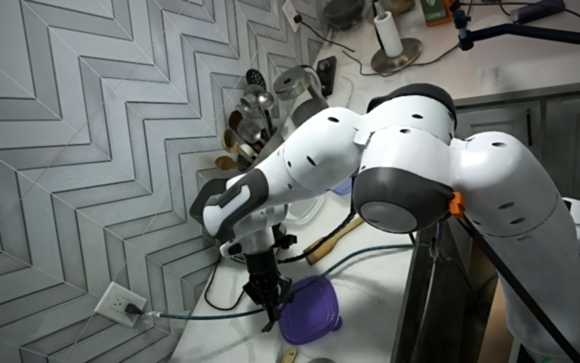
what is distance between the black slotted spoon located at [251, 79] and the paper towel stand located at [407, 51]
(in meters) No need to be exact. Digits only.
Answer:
0.6
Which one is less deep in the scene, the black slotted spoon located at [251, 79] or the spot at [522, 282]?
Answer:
spot at [522, 282]
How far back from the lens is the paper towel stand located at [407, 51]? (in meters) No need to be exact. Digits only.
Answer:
1.4
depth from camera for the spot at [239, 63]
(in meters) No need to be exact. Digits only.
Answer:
1.3
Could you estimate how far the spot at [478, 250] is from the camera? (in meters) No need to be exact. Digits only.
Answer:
1.8
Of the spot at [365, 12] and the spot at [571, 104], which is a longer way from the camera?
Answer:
spot at [365, 12]
